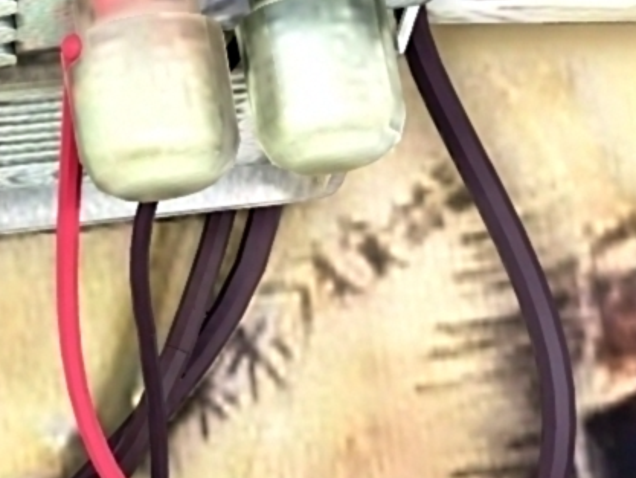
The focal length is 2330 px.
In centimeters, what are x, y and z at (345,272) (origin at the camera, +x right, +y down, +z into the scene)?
(0.6, 0.8, 52.7)

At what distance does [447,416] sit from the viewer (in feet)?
1.708

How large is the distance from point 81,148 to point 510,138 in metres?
0.193

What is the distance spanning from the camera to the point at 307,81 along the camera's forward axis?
14.30 inches

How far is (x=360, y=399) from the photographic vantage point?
1.703ft

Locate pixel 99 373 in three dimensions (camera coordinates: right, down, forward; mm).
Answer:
(-48, 30, 513)

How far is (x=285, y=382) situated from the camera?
20.39 inches

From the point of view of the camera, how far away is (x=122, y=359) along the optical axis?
1.688ft

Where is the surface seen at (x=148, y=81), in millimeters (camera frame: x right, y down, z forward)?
(-26, -24, 360)

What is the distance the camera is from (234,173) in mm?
503

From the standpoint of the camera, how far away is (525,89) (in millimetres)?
545

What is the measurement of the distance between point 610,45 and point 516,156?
1.46 inches

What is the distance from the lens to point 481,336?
52.7cm

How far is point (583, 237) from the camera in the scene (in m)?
0.537
